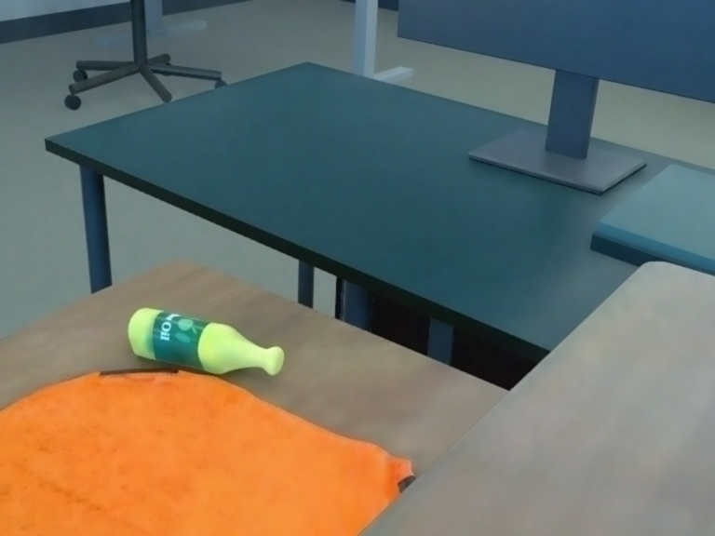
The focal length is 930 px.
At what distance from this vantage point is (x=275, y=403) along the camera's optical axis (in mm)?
594

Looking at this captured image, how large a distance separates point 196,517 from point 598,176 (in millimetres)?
860

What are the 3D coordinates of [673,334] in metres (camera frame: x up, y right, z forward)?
(-0.032, 0.150, 0.442)

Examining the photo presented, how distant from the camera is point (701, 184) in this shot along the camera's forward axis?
114.9 cm

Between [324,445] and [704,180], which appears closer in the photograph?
[324,445]

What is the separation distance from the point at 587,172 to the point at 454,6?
297mm

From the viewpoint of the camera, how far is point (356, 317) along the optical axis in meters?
1.010

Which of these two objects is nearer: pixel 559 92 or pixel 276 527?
pixel 276 527

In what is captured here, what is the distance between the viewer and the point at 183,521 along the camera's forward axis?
1.607 ft

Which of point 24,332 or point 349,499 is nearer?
point 349,499

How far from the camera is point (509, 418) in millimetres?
374

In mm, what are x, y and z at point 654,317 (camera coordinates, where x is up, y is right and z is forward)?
(-24, 145, 456)

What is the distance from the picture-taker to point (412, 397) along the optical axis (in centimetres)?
60.7

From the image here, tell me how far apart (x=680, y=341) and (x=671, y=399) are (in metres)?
0.053

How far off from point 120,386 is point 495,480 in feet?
1.071

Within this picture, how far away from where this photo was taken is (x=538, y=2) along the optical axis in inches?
47.55

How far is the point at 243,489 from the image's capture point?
1.692 feet
